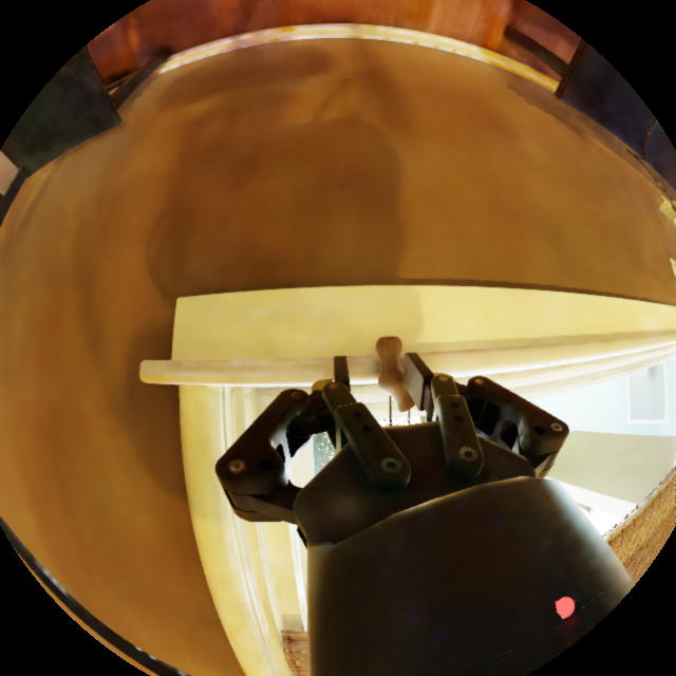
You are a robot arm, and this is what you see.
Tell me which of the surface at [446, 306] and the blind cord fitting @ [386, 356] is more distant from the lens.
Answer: The surface at [446, 306].
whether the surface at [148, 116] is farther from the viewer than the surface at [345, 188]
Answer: Yes
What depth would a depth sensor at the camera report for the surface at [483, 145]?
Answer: About 29.4 cm from the camera.
